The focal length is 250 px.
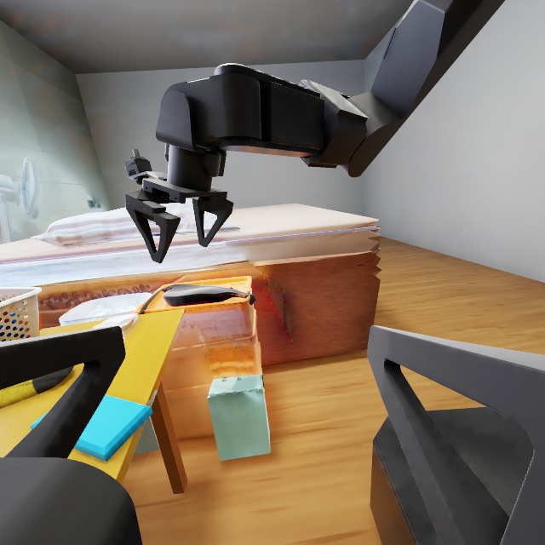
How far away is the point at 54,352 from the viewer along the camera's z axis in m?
0.070

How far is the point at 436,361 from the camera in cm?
6.1

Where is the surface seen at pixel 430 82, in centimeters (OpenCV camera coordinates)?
(23.4, -28.2, 36.7)

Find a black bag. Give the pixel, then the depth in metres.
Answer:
(183, 296), 0.668 metres

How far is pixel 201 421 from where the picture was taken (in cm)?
81.1

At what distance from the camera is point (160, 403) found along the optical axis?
1.935 feet

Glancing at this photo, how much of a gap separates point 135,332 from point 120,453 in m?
0.300

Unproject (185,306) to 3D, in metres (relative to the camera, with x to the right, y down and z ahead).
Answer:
(-0.241, 0.095, 0.685)

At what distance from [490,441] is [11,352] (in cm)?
73.9

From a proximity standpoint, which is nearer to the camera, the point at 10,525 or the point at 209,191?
the point at 10,525

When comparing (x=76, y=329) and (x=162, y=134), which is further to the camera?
(x=76, y=329)

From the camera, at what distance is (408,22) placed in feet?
1.128

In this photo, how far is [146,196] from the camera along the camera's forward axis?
30.6 centimetres

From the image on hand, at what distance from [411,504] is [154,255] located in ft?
1.865

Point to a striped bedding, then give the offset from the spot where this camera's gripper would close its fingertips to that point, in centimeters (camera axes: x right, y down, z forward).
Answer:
[117,224], offset (-65.9, -23.5, 96.8)

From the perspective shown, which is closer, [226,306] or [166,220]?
[166,220]

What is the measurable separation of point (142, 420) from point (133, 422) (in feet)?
0.042

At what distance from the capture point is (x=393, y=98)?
0.406 meters

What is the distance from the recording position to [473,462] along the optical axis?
0.464 metres
